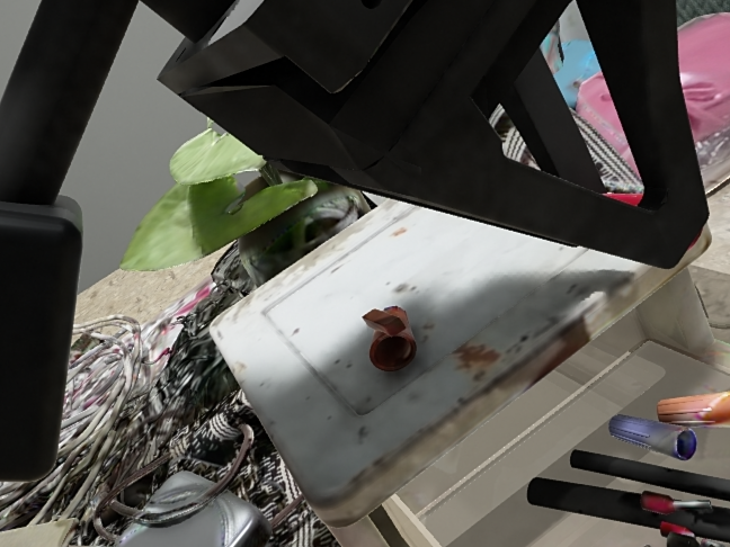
Could you work out the distance between the orange wire nut located at x=711, y=417 and pixel x=208, y=78 in mm?
153

Between the orange wire nut located at x=711, y=417 and pixel x=656, y=125, which is nearer the lens?
pixel x=656, y=125

Depth of pixel x=549, y=366 from the viewer in mm?
176

What's the z-distance of pixel x=317, y=432 from the camera in mm?
184

Could you estimate how far pixel x=678, y=247 is from the camera in mm?
145

How far is pixel x=719, y=89 from where the picture was taken in mm?
479

Pixel x=518, y=312 and pixel x=208, y=78: which is further from the camera?
pixel x=518, y=312

